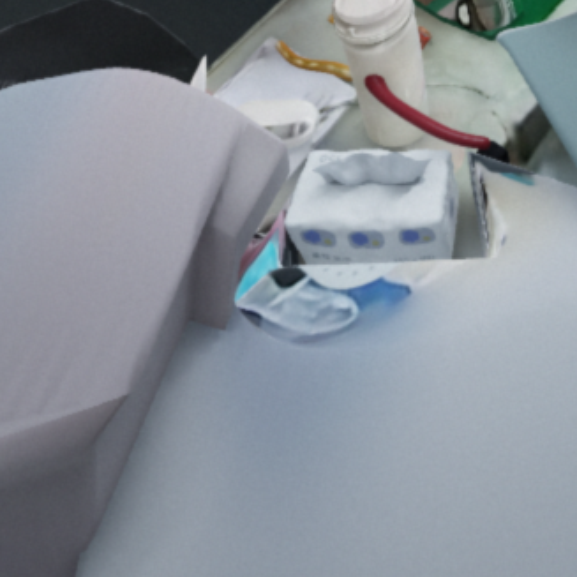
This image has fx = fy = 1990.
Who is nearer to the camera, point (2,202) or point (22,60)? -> Point (2,202).
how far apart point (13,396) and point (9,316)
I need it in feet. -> Straight line: 0.3 feet.
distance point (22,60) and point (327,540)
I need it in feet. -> ~4.8 feet
